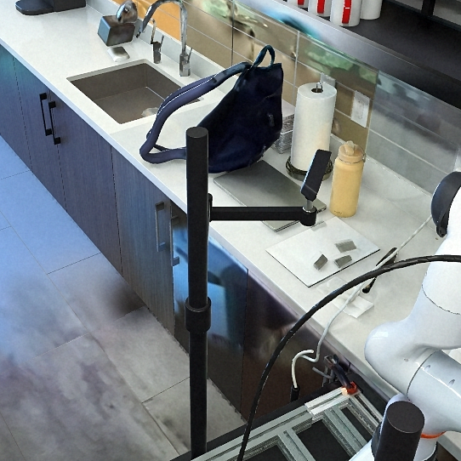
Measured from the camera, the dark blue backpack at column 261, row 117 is 233 centimeters away.
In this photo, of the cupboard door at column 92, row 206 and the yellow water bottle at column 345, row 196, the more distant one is the cupboard door.
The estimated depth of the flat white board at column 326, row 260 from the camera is 198 centimeters.
